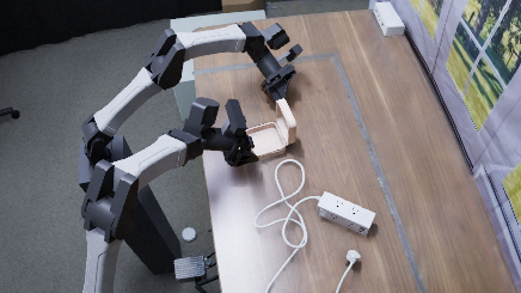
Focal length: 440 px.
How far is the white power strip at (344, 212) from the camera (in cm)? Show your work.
Actual span ≈ 14.0 cm
Opposite edges: (319, 202), (371, 224)
Span in pixels = sqrt((371 - 319)^2 + (224 - 202)^2) = 56 px
Distance from the camera = focal length * actual span / span in pixels = 440 * 14.0 / 56 = 110.0 cm
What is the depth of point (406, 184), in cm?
119.1
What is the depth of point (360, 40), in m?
1.468
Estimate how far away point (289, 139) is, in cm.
117.1
